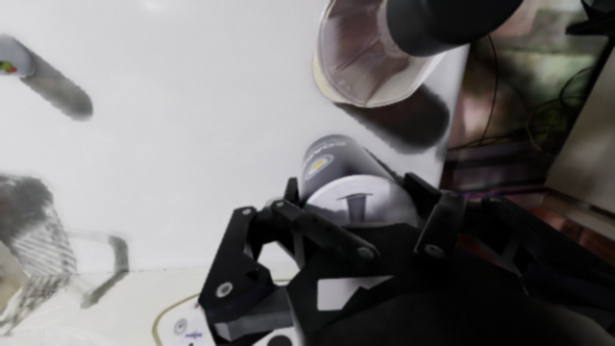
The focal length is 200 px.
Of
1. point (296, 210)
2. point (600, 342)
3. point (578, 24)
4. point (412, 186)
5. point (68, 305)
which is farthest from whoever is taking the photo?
point (578, 24)

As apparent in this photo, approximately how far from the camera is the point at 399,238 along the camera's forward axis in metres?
0.088

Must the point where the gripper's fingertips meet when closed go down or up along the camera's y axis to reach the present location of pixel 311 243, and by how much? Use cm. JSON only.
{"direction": "down", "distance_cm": 2.9}

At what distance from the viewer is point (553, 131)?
115.6cm

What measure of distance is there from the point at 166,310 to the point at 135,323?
0.042 m

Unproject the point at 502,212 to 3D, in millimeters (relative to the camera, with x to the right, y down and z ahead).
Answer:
(97, 20, 98)

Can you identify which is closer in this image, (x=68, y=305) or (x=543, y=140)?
(x=68, y=305)

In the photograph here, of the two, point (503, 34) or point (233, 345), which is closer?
point (233, 345)

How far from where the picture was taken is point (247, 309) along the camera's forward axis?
0.066 metres

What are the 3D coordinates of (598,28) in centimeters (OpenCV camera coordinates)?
(143.1, -71.2, 96.5)

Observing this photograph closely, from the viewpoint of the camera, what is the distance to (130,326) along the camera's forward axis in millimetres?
278

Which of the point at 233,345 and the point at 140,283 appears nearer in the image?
the point at 233,345

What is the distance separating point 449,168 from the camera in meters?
1.085

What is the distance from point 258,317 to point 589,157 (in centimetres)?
158.8

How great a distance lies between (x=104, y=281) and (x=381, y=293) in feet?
1.520

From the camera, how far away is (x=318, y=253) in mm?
85

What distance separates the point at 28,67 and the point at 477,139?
1.635m

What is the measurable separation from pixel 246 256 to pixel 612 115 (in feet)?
5.179

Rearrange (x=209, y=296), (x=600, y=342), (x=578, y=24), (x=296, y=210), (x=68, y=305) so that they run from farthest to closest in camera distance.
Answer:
(x=578, y=24), (x=68, y=305), (x=296, y=210), (x=209, y=296), (x=600, y=342)

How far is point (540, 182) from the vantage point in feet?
3.626

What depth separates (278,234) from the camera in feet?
0.376

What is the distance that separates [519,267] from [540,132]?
167.9 centimetres

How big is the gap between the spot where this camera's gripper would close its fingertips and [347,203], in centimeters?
4.5

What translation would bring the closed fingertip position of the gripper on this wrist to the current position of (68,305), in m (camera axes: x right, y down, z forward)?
(-0.399, 0.196, 0.128)

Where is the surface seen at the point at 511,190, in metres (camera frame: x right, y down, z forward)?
(1.146, 0.100, 1.100)

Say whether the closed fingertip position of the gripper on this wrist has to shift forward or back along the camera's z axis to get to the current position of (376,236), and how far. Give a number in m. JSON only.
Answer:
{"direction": "back", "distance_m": 0.081}

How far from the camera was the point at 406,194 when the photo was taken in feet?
0.420
